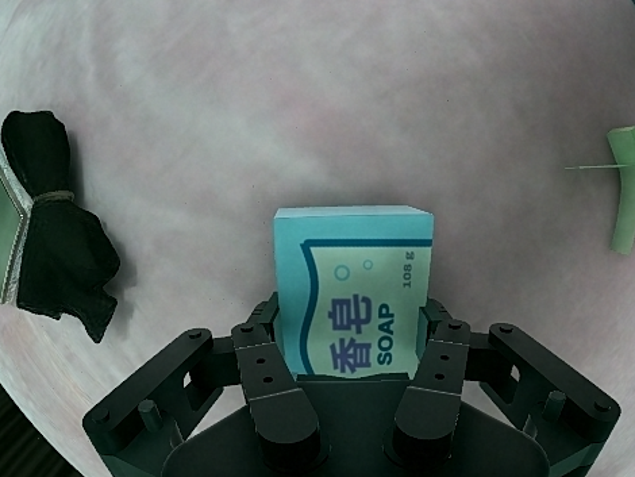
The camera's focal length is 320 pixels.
Q1. What's the depth to point 129,27?
A1. 14.0 centimeters

Q2. Calculate the distance from point 129,27 to point 476,292.
A2. 25.3 centimeters

Q3. What depth does the camera see point 564,177 at?
A3. 13.7 centimeters

Q4. How far off is point 580,20 from whoever took this picture?
A4. 11.5 centimeters

Q5. How far away from the viewer does point 476,292 sit?
A5. 15.4 centimeters

Q6. I want to know how far point 372,283 is from the camera.
A6. 12.2 centimeters

Q7. is point 306,331 behind point 191,416 depth-wise
A7. Yep

